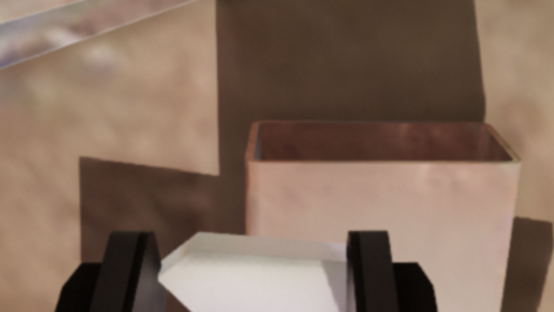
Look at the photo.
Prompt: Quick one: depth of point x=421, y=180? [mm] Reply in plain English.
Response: Looking through the camera, point x=421, y=180 is about 190 mm away.

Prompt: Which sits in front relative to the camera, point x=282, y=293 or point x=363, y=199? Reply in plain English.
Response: In this photo, of point x=282, y=293 and point x=363, y=199, the one closer to the camera is point x=282, y=293.

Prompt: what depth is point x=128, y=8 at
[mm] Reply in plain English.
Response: The z-distance from the camera to point x=128, y=8 is 210 mm.

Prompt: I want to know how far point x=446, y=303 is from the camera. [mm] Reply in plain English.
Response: Looking through the camera, point x=446, y=303 is about 203 mm away.

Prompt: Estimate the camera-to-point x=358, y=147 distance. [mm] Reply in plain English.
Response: The range from the camera to point x=358, y=147 is 227 mm.

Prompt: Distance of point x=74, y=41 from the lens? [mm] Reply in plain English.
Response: Point x=74, y=41 lies at roughly 214 mm from the camera.

